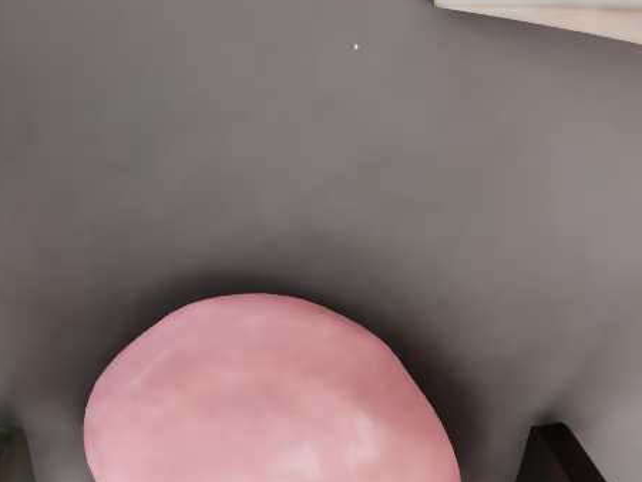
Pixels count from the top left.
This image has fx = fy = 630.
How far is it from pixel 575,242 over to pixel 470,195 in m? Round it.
approximately 0.02 m

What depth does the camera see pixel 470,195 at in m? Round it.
approximately 0.09 m

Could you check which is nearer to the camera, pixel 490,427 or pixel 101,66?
pixel 101,66

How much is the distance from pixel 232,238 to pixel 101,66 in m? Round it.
approximately 0.03 m

